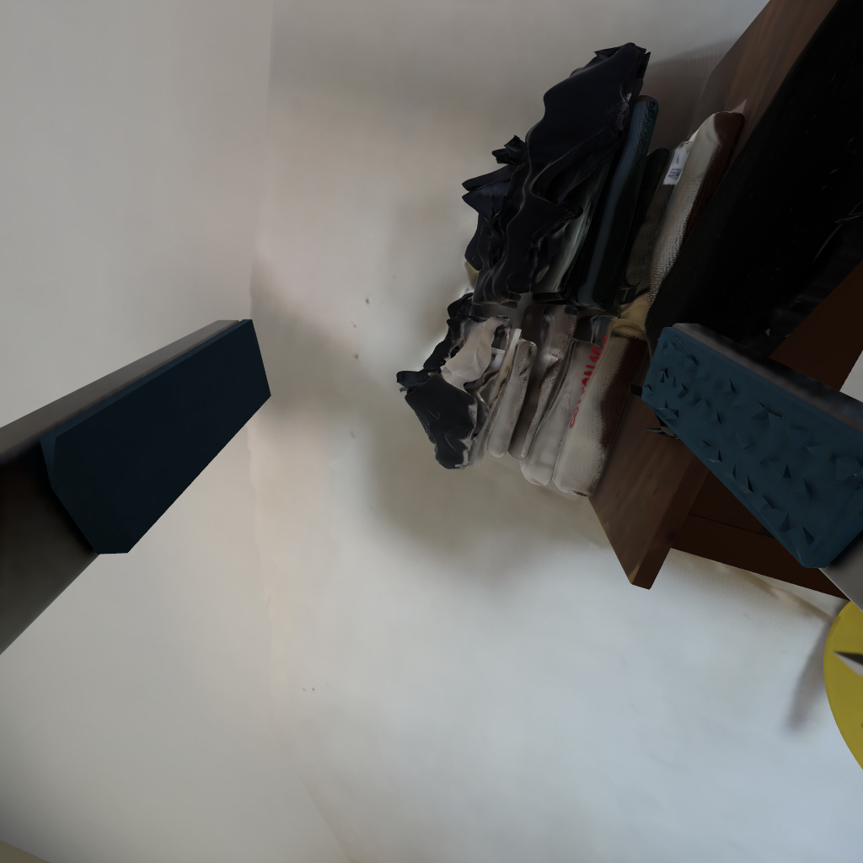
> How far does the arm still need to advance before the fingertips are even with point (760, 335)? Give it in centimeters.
17.4 centimeters.
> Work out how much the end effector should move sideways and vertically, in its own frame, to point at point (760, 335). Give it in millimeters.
213 millimeters to the right and 45 millimeters down.
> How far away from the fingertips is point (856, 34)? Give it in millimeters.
382 millimeters.
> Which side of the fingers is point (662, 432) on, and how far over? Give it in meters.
0.197 meters to the right.
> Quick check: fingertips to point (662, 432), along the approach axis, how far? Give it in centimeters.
21.2 centimeters.
